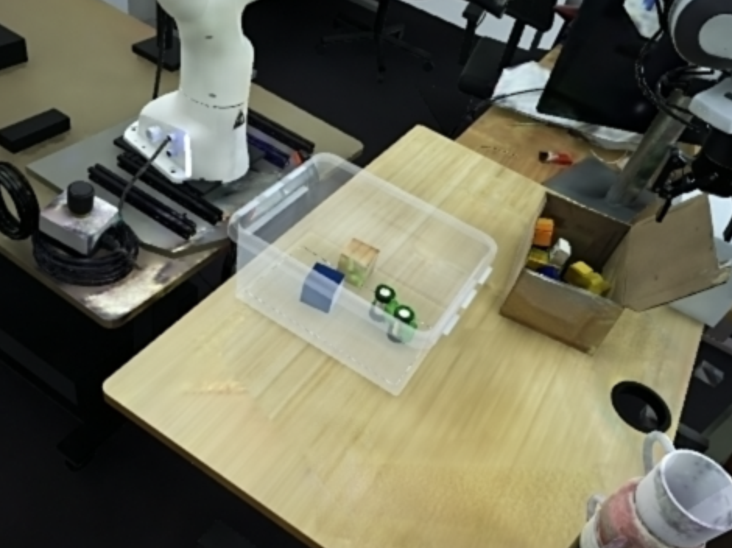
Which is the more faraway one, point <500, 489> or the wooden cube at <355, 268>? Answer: The wooden cube at <355, 268>
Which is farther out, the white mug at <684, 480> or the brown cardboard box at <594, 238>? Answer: The brown cardboard box
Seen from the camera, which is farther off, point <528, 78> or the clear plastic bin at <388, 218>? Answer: Point <528, 78>
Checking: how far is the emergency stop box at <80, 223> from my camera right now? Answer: Approximately 87.5 cm
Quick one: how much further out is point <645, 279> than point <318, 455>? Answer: Approximately 17.4 cm
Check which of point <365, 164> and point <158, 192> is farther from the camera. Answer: Point <365, 164>
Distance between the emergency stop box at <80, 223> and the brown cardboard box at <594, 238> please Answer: Approximately 85.2 cm
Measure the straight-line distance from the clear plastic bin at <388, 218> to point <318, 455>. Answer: Approximately 38.2 cm
